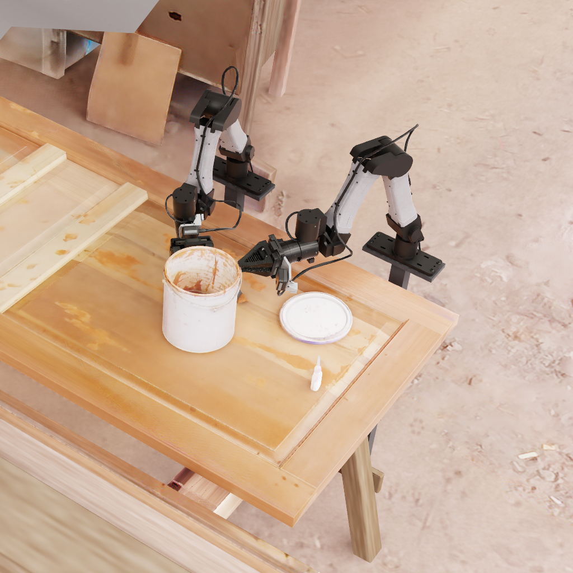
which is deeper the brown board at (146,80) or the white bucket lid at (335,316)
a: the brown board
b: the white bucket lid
a
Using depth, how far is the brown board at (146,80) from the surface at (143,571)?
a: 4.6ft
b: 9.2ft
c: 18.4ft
b
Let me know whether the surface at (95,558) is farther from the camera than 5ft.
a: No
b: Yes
b
